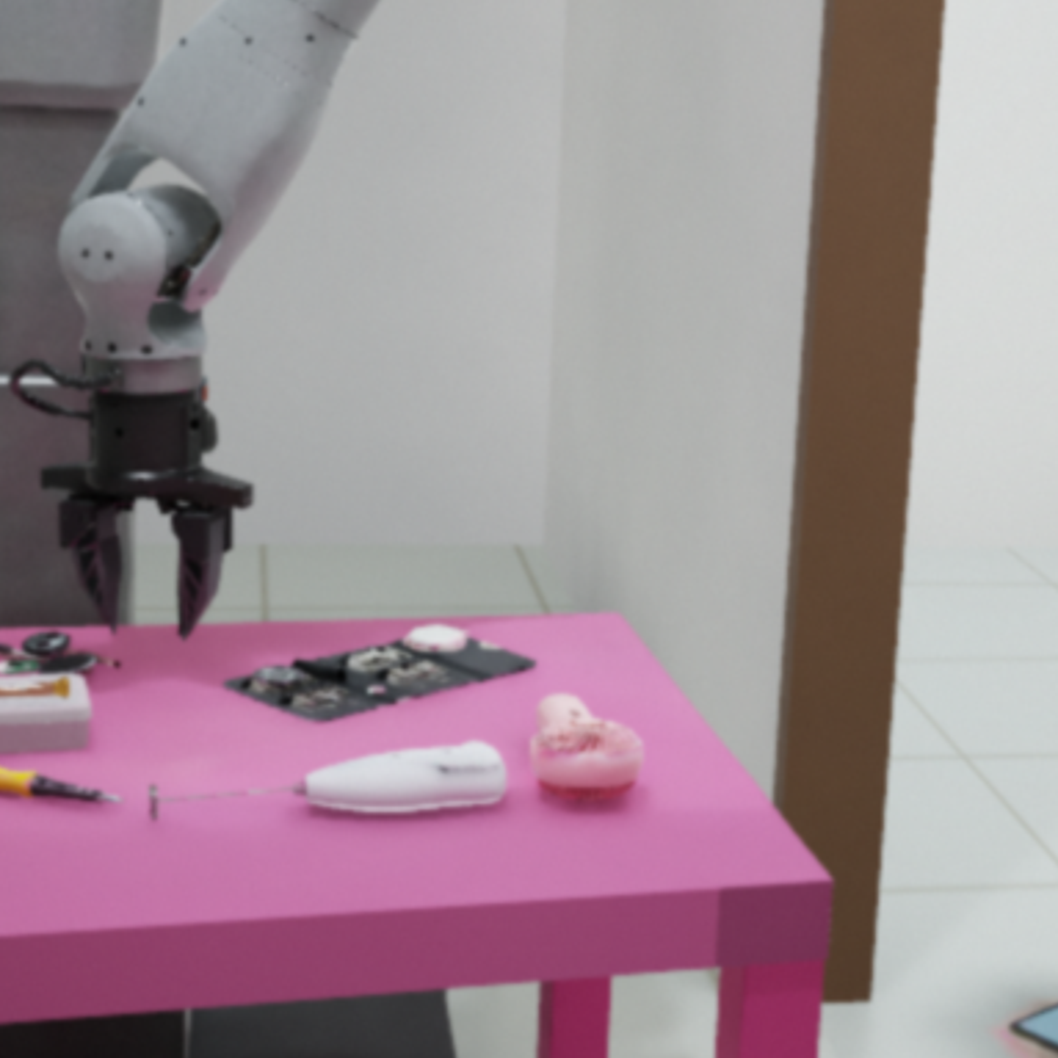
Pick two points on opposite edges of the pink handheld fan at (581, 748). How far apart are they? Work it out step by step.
True size ≈ 6.9 cm
Opposite edges: (530, 740), (642, 759)
Apparent size = √((642 − 530)² + (759 − 740)²) = 114 px
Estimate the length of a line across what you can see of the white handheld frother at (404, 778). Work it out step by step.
True size ≈ 12.5 cm
Opposite edges: (293, 790), (505, 769)
Apparent size = √((505 − 293)² + (790 − 769)²) = 213 px
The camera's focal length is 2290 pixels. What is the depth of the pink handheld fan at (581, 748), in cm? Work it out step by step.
Depth = focal length × true size ÷ apparent size = 2290 × 6.9 ÷ 114 = 138.6 cm
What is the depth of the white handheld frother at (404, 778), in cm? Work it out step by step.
Depth = focal length × true size ÷ apparent size = 2290 × 12.5 ÷ 213 = 134.4 cm
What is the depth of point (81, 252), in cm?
146.6
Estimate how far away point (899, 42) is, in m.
2.020
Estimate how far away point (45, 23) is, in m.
1.672
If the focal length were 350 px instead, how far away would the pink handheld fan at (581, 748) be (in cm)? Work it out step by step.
Depth = focal length × true size ÷ apparent size = 350 × 6.9 ÷ 114 = 21.2 cm
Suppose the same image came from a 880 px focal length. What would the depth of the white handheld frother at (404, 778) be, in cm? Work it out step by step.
Depth = focal length × true size ÷ apparent size = 880 × 12.5 ÷ 213 = 51.6 cm
